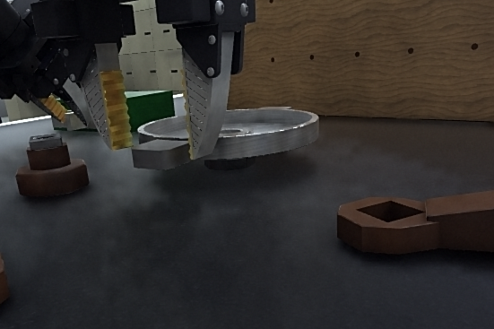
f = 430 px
For a two-finger grasp, how wide is the knob? Don't use digits. Answer: Thirty-eight millimetres.
From the camera, how far is the lid located at [272, 125]? Don't use digits. Answer: Three hundred thirteen millimetres.
Which has the larger distance to the camera, the knob or the handle located at [433, 220]? Answer: The knob.
